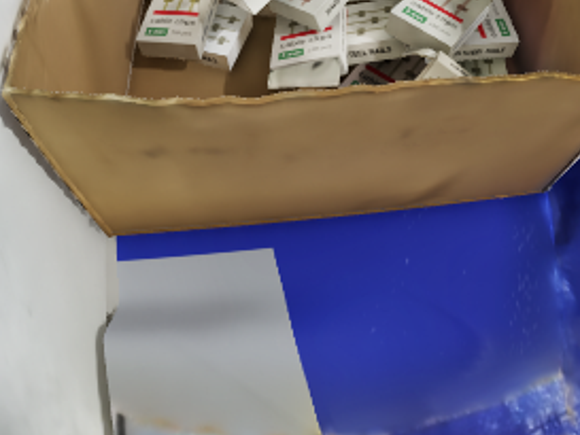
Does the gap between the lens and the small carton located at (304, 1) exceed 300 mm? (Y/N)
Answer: Y.
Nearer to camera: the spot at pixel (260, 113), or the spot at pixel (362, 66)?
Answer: The spot at pixel (260, 113), I think.
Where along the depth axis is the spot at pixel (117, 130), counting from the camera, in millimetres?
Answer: The spot at pixel (117, 130) sits about 281 mm away.
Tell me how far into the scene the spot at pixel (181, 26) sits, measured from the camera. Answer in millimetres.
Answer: It's 452 mm away.
